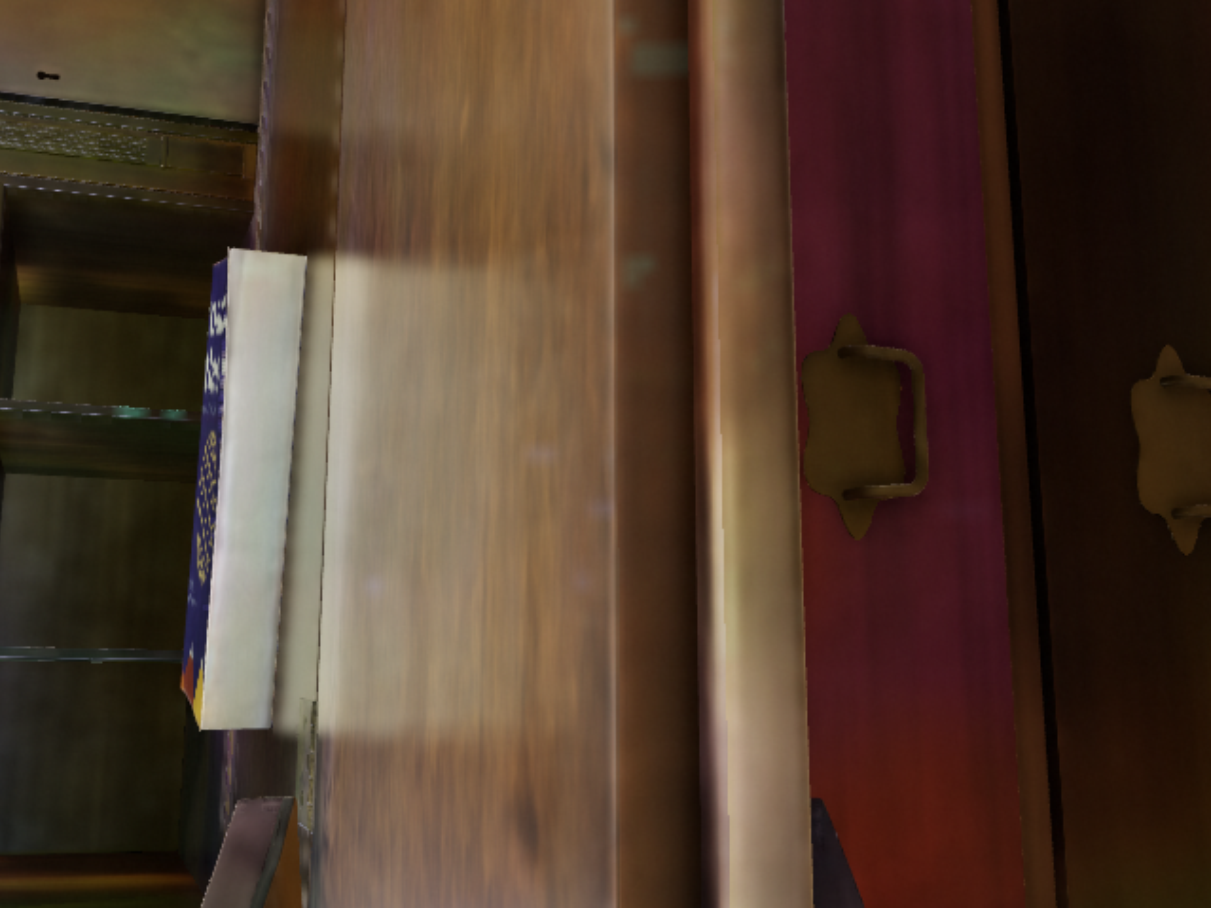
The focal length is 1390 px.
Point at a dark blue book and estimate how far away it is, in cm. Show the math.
Position in the image: (235, 529)
Endpoints: (224, 729), (260, 250)
Apparent size = √((260 − 224)² + (729 − 250)²) = 480 px
Actual size ≈ 18.9 cm
Depth = focal length × actual size / apparent size = 1390 × 18.9 / 480 = 54.7 cm
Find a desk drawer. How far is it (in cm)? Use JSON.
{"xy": [1151, 833], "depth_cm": 54.8}
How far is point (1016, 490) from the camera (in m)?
0.566
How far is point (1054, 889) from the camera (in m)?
0.536
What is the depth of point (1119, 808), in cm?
54.6
